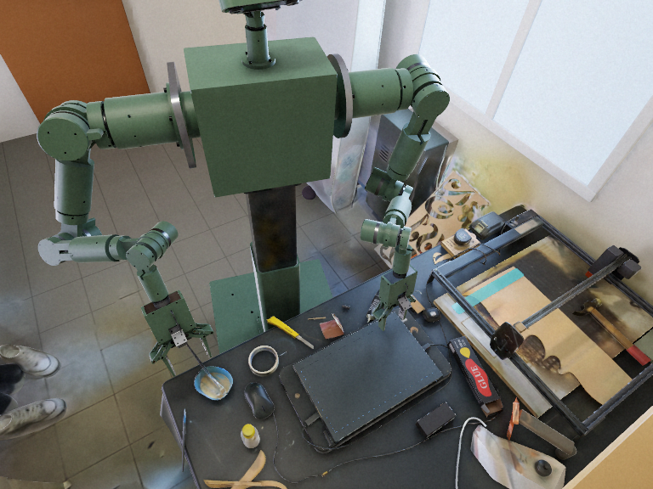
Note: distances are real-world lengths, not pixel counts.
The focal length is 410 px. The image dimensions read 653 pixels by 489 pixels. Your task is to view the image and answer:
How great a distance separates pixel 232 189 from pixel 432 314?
0.75 m

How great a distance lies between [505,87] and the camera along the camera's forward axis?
1597mm

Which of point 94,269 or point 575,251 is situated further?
point 94,269

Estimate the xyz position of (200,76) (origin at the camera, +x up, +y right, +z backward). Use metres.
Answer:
(0.334, -0.251, -0.816)

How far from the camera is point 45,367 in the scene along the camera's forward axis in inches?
76.14

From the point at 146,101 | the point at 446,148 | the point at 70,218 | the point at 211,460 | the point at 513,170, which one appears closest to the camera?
the point at 146,101

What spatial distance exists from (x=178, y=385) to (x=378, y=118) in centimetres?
183.3

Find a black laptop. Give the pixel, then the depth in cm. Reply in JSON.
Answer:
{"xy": [371, 379], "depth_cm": 116.5}

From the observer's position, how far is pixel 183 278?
7.638 feet

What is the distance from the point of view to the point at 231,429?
1.11 metres

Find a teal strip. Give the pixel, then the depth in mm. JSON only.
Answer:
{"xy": [496, 286], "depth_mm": 1422}

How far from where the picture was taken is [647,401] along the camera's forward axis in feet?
3.97

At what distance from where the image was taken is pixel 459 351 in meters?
1.24

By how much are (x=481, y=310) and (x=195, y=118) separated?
3.459 ft

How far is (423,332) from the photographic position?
1.30 meters

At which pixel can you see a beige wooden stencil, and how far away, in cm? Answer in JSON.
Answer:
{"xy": [443, 228], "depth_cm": 199.7}

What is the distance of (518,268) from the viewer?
58.41 inches

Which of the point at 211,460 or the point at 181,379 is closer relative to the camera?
the point at 211,460

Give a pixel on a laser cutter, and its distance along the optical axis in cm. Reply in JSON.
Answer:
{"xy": [507, 333], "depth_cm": 116.5}

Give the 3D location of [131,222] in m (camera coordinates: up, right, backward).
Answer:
(0.136, -1.225, -2.577)

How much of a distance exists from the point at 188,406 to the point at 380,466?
1.788 ft
